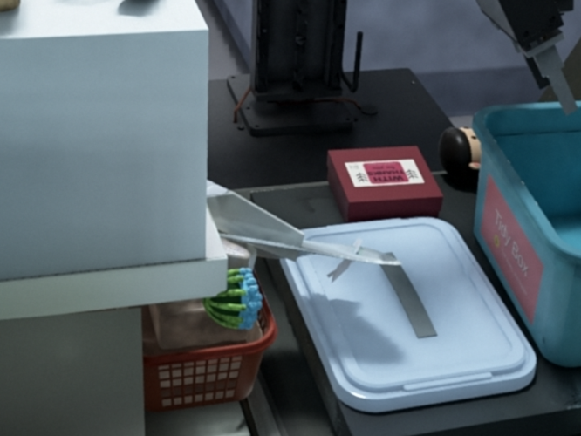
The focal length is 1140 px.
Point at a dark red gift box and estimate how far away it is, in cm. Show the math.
Pixel: (385, 196)
Edge pixels: (330, 187), (435, 182)
Span in the image = sqrt((435 - 330)^2 + (187 - 182)^2) = 105 px
Real span: about 12.0 cm
Distance = focal length * real span / span in the image = 1140 * 12.0 / 105 = 130.3 cm
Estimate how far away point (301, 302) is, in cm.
111.4
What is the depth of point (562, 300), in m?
1.036
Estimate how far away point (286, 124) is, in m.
1.781
